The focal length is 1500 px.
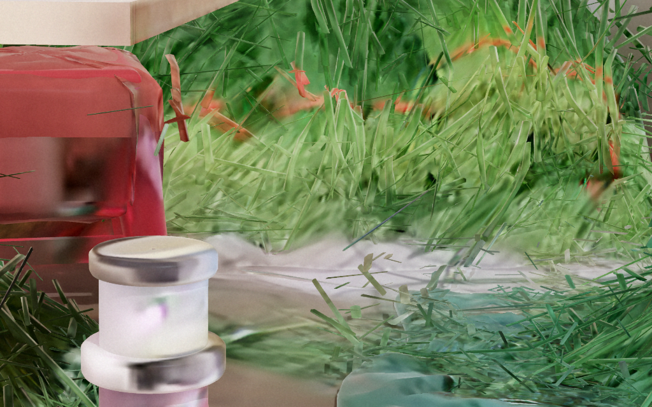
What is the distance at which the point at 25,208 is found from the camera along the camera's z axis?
1.45 meters

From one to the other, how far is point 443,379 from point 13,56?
558 millimetres

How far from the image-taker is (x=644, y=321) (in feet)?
4.27

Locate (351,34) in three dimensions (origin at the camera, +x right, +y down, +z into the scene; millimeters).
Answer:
(31, -206, 1821)

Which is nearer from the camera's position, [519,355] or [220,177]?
[519,355]

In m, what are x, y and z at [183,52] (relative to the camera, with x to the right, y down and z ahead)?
(-0.182, -0.192, 1.907)

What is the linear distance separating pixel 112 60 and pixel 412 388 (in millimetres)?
513

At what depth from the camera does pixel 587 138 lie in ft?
5.75

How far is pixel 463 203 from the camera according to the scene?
1742 mm

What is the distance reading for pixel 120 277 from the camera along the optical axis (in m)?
0.76

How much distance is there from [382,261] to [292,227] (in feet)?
0.39

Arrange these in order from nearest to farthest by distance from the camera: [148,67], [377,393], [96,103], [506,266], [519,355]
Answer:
[377,393] < [519,355] < [96,103] < [506,266] < [148,67]

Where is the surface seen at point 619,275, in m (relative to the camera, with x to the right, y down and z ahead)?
(0.274, 0.067, 1.401)

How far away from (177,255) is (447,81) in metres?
1.06

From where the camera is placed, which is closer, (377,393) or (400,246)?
(377,393)

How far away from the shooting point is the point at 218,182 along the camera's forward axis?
1.74 m

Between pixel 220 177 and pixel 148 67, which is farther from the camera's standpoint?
pixel 148 67

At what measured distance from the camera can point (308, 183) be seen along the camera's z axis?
1746mm

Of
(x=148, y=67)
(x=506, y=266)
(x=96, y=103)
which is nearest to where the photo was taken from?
(x=96, y=103)

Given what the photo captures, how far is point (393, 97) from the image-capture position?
181.8cm

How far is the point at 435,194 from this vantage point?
171.0 centimetres

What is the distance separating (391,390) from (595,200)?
2.011 feet

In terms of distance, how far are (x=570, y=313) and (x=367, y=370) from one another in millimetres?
190
